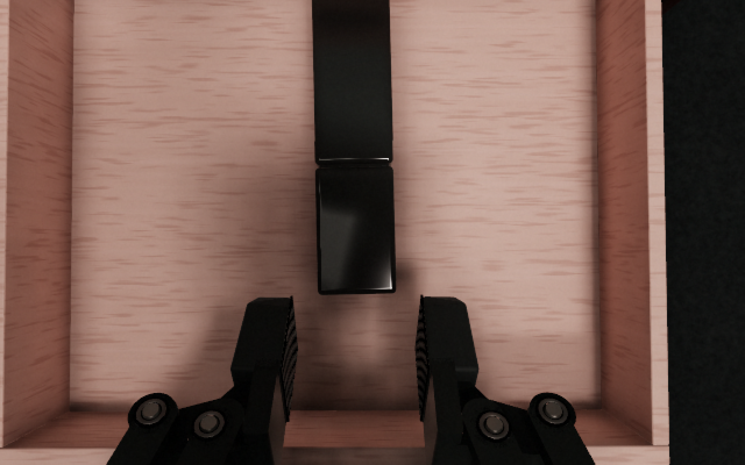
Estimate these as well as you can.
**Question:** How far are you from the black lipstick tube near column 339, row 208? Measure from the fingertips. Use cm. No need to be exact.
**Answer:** I estimate 3 cm.

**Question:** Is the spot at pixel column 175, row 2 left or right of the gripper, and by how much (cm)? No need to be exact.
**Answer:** From here, 5 cm left.

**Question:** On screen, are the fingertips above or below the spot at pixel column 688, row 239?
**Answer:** In the picture, the fingertips are below the spot at pixel column 688, row 239.

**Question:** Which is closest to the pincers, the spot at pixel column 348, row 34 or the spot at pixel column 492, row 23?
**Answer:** It's the spot at pixel column 348, row 34.

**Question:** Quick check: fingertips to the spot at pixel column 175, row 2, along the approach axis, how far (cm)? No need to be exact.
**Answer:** Roughly 9 cm ahead of the tips.

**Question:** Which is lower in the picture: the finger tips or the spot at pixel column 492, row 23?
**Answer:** In the picture, the finger tips appear lower than the spot at pixel column 492, row 23.

